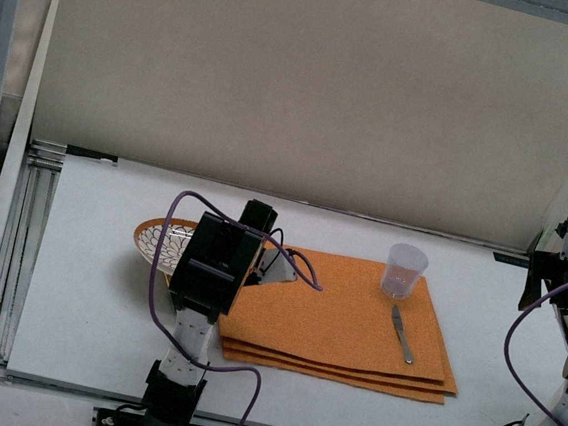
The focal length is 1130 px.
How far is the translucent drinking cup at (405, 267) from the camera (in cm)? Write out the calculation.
Real size ~ 11.4 cm
Edge pixels: (397, 298), (412, 245)
Apparent size = sqrt((412 - 397)**2 + (298 - 245)**2) = 55 px
Depth = focal length * real size / apparent size = 1130 * 11.4 / 55 = 234.2 cm
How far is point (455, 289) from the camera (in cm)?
242.2
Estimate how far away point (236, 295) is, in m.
1.54
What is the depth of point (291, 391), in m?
2.01
